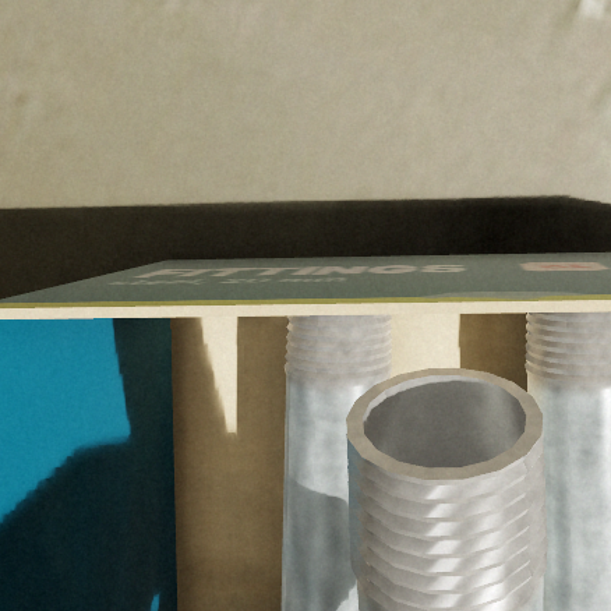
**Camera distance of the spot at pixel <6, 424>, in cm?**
10.2 cm

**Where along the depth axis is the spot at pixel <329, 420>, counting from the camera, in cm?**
12.8 cm

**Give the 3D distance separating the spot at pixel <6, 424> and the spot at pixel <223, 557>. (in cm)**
7.0 cm

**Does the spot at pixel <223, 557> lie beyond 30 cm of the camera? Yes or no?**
No

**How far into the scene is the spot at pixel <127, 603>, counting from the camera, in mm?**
136 mm

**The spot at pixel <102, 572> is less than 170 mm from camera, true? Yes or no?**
Yes

